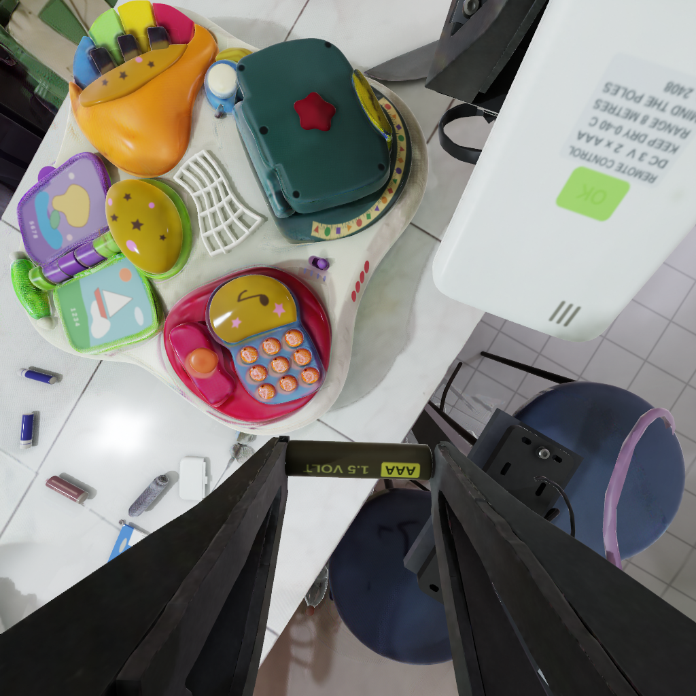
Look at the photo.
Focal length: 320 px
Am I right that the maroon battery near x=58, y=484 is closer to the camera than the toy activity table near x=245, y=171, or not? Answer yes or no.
no
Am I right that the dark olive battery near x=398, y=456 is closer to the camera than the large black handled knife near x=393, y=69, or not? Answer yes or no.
yes
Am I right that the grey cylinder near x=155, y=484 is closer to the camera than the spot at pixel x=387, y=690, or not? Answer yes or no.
yes
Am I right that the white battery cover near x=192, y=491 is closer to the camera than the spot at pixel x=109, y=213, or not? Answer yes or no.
no
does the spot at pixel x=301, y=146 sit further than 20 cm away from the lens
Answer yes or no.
yes
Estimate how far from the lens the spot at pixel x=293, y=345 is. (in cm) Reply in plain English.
The distance between the lens and the spot at pixel x=293, y=345 is 28.7 cm.
